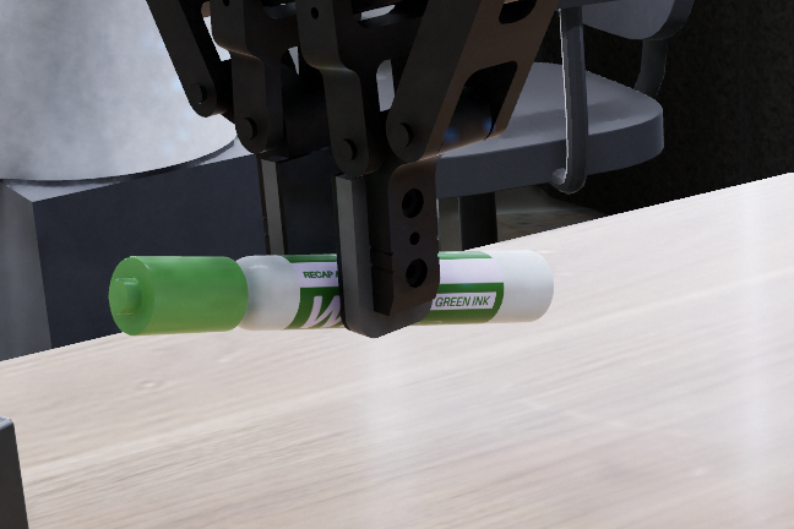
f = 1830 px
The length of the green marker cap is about 30 mm.
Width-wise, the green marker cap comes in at 16 mm.
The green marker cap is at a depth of 373 mm.
